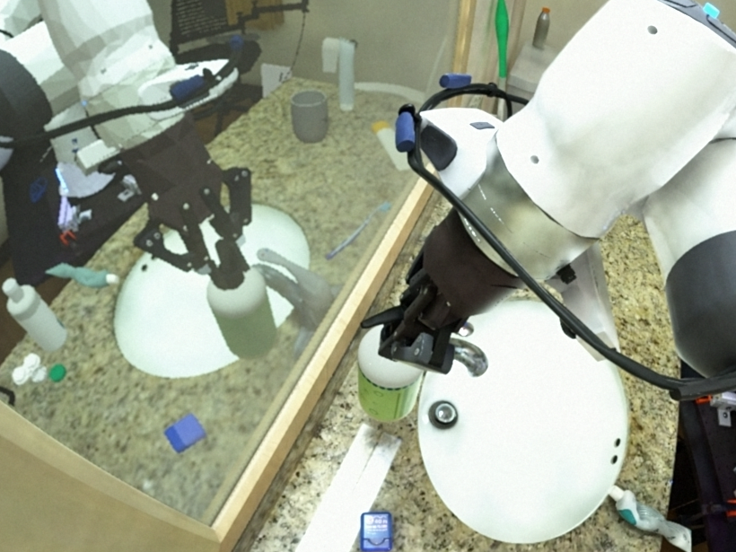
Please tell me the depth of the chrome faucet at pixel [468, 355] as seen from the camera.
About 23.2 inches.
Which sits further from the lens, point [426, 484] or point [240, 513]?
Point [426, 484].
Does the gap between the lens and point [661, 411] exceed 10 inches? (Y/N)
Y.
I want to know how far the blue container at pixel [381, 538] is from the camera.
About 19.3 inches.
